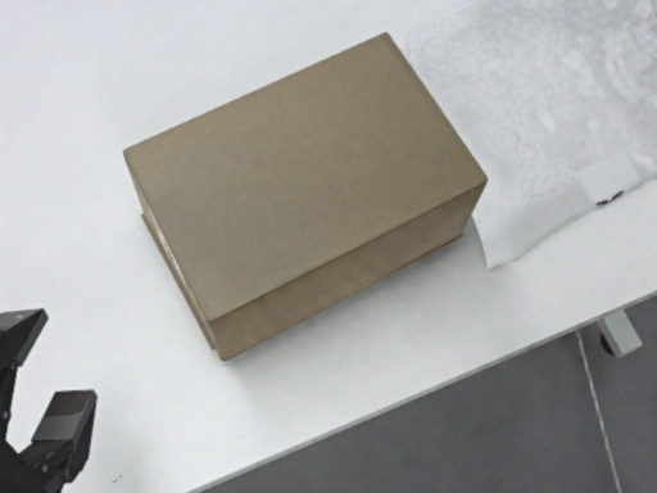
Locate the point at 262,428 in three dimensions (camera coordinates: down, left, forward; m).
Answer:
(0.135, 0.049, 0.657)

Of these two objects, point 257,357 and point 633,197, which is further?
point 633,197

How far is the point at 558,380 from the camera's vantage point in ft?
4.925

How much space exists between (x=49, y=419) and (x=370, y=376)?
0.826 feet

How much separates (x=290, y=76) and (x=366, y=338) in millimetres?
208

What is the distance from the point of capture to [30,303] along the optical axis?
68.6 cm

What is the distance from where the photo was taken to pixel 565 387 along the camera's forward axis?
1.497 m

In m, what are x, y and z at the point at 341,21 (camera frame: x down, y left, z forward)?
(-0.204, -0.012, 0.799)

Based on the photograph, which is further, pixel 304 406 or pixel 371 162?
pixel 304 406

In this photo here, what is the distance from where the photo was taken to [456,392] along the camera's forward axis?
4.874 ft

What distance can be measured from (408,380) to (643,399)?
959 mm

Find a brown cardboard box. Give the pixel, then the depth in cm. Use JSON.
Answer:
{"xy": [218, 208], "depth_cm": 60.1}

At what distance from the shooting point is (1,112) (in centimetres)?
74.9

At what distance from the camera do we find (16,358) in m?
0.459

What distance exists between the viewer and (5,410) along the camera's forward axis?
0.449 meters

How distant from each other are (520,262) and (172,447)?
310mm

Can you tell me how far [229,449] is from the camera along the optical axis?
2.133 ft

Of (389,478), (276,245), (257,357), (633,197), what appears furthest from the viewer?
(389,478)
